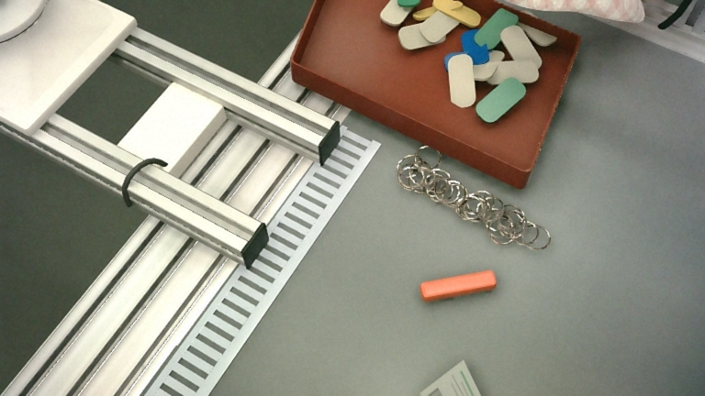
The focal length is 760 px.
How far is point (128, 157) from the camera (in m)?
0.621
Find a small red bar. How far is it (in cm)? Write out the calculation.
Pixel: (444, 291)
Opposite edges: (420, 292), (495, 279)
Size in pixels = sqrt((495 - 420)**2 + (292 - 279)**2) = 76 px
Physical size ~ 5.9 cm
Depth = focal length * physical size / size in pixels = 760 * 5.9 / 76 = 59.0 cm
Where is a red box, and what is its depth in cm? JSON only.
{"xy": [524, 65], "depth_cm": 67.6}
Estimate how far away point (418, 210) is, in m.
0.626
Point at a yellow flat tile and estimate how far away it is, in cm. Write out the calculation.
Pixel: (464, 12)
Opposite edges: (425, 9), (480, 16)
Size in pixels = sqrt((480 - 425)**2 + (16 - 9)**2) = 55 px
Physical size ~ 5.1 cm
Depth = focal length * physical size / size in pixels = 760 * 5.1 / 55 = 70.5 cm
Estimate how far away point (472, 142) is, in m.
0.645
